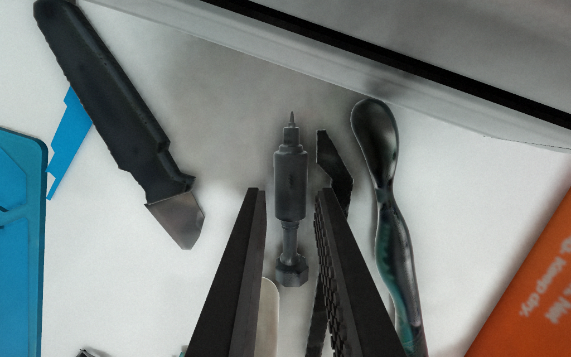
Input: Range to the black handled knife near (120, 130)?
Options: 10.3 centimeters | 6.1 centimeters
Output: 10.3 centimeters
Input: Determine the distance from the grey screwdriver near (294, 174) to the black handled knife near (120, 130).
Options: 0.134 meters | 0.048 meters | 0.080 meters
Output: 0.080 meters
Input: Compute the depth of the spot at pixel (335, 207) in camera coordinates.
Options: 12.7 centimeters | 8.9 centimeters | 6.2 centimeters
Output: 8.9 centimeters
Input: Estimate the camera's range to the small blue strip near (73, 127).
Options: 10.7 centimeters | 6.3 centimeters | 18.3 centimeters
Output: 10.7 centimeters
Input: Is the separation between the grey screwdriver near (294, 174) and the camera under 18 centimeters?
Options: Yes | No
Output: Yes
